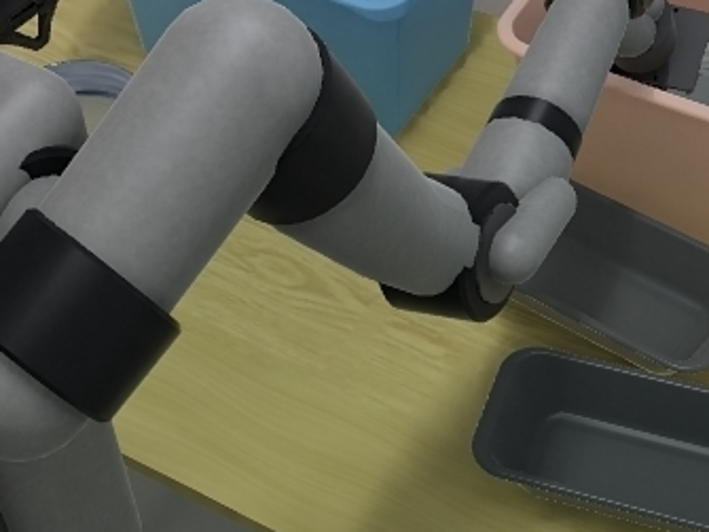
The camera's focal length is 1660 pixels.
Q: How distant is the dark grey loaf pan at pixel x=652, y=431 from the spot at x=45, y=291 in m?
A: That's roughly 0.66 m.
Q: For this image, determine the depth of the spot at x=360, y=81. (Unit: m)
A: 1.47 m, roughly.
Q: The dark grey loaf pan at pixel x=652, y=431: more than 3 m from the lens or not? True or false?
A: False.
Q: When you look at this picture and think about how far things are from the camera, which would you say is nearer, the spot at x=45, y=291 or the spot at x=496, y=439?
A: The spot at x=45, y=291 is nearer.
